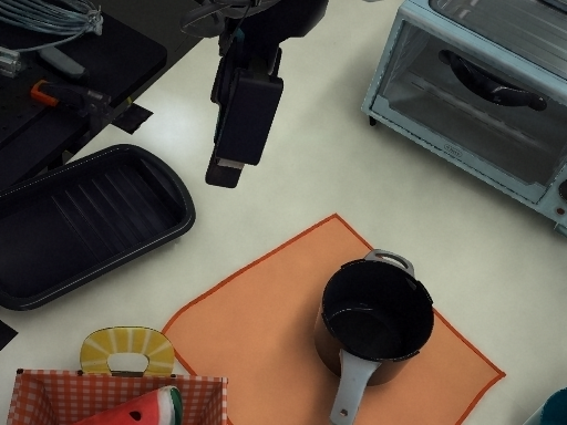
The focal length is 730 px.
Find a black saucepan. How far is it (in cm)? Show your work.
Pixel: (377, 315)
Edges: (322, 299), (401, 371)
Size in pixels = √((401 − 322)² + (371 − 299)²) = 107 px
True size ≈ 11.1 cm
Depth = focal length × true size ÷ size in pixels = 730 × 11.1 ÷ 107 = 75.7 cm
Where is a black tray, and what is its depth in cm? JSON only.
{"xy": [135, 190], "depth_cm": 87.4}
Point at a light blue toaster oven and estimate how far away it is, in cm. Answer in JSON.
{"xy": [483, 107], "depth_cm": 88.5}
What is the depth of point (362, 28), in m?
1.161
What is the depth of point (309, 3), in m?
0.420
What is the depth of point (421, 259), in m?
0.893
